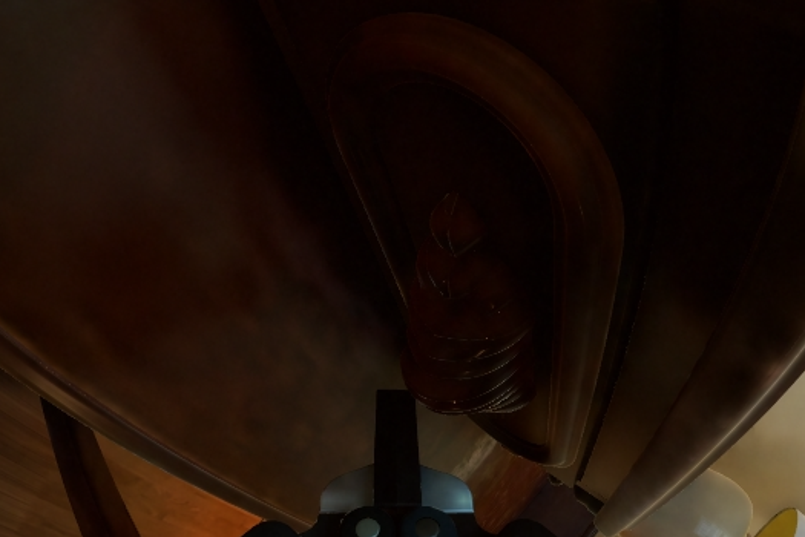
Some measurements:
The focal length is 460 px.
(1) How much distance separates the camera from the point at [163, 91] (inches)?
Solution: 3.2
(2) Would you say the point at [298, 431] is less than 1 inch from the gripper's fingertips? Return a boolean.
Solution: false
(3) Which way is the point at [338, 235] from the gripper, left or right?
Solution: left
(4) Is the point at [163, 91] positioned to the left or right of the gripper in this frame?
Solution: left
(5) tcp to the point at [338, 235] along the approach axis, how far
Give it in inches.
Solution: 1.5
